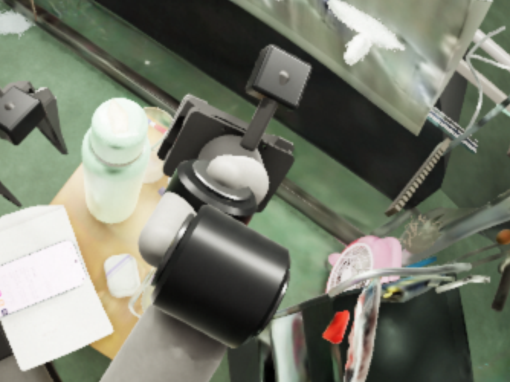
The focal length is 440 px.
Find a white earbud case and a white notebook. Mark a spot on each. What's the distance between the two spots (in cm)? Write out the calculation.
White earbud case: at (116, 269), depth ≈ 60.9 cm
White notebook: at (74, 309), depth ≈ 57.7 cm
Difference in the image plane ≈ 8.0 cm
Depth difference = 60.9 − 57.7 = 3.2 cm
Distance = √(difference in the image plane² + depth difference²) = √(8.0² + 3.2²) = 8.6 cm
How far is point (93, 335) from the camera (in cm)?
57.3
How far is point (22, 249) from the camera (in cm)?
59.5
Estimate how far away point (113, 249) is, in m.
0.64
